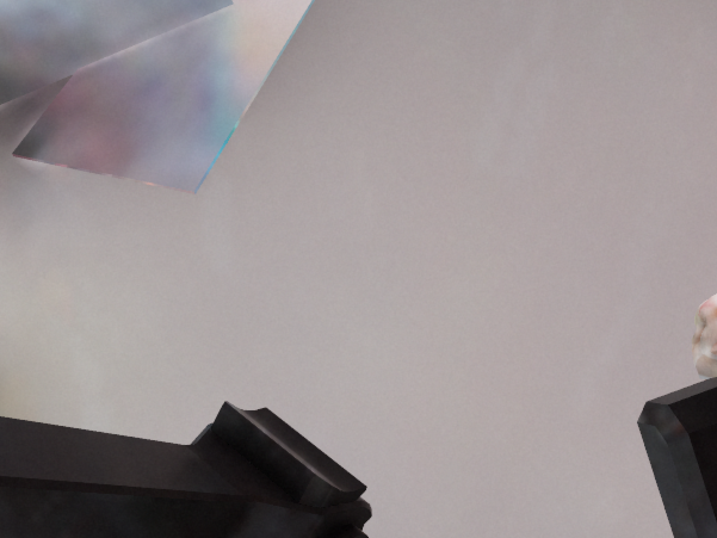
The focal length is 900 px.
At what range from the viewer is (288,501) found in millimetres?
363

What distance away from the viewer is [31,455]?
27.6 cm

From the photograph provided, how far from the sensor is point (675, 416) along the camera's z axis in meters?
0.28

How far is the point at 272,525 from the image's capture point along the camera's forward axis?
36.1cm

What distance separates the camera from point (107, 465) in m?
0.30

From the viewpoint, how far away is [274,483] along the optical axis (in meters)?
0.37

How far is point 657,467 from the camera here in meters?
0.30

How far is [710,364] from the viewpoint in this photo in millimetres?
390
